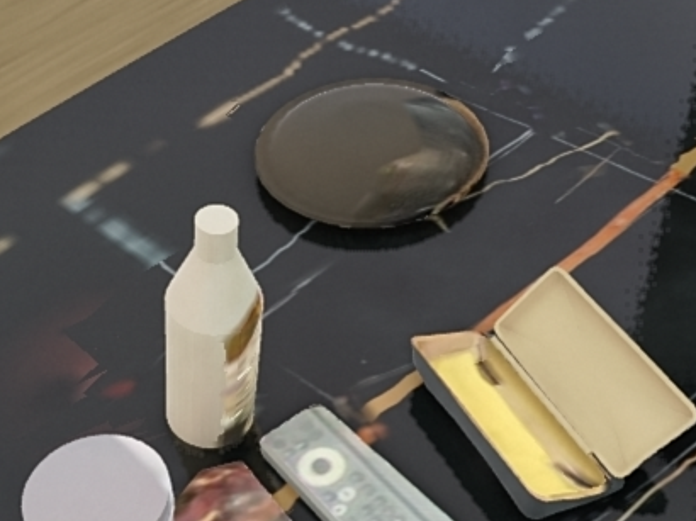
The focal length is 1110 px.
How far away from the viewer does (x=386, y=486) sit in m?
0.751

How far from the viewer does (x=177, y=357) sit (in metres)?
0.732

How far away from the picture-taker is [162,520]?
0.641 meters

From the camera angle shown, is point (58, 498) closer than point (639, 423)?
Yes

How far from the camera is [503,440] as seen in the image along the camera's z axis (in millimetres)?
790

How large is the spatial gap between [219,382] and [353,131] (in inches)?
13.29

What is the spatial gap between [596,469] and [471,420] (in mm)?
93

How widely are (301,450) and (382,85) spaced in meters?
0.419

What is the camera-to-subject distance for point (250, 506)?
2.426ft

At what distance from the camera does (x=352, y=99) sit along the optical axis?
1.043 meters

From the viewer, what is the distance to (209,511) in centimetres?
73.4

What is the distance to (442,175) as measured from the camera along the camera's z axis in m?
0.974

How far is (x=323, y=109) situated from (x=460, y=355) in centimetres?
30.2

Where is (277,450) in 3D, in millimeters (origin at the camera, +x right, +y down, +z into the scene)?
(-49, 134, 774)

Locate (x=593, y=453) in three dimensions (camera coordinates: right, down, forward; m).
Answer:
(0.164, 0.132, 0.772)

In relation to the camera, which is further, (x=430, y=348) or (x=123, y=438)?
(x=430, y=348)

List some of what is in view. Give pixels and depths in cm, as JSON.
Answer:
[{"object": "open glasses case", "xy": [544, 438], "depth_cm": 79.2}, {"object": "cream bottle", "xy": [214, 341], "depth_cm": 70.9}, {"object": "dark round dish", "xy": [399, 170], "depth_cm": 97.1}, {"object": "grey remote control", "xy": [372, 509], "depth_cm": 73.7}, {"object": "jar", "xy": [123, 486], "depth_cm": 65.1}]
